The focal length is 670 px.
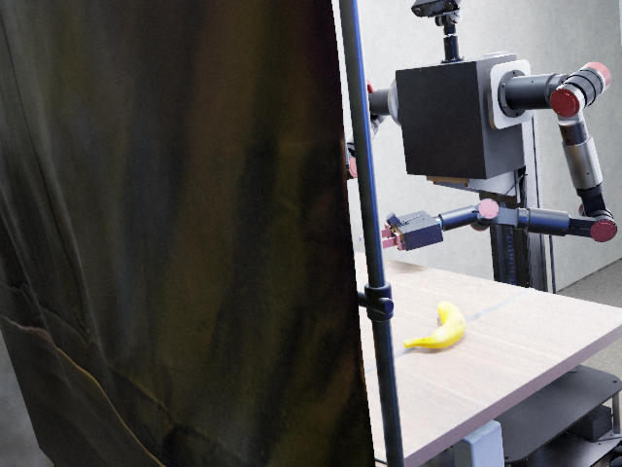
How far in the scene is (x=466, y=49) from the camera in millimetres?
2945

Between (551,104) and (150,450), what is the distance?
1.129 m

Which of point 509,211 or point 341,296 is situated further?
point 509,211

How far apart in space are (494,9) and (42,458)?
8.421 ft

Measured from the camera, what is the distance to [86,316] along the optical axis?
120.7 centimetres

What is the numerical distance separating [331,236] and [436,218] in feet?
3.355

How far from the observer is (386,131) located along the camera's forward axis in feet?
8.919

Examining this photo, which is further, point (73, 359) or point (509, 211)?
point (509, 211)

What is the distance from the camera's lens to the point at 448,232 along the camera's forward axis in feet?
9.801

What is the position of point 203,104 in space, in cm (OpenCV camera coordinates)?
(-10.5, -12.6, 65.2)

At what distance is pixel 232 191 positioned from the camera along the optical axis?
0.652m

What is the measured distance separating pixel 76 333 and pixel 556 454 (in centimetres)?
146.4

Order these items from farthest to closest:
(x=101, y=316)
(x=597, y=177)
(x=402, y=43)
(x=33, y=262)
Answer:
(x=402, y=43) > (x=597, y=177) > (x=33, y=262) > (x=101, y=316)

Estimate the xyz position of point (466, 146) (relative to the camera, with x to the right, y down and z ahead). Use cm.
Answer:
(40.5, -22.6, 173.2)

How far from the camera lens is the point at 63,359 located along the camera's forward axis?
1.416m

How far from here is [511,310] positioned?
4.018 feet

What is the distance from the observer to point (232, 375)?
0.745 m
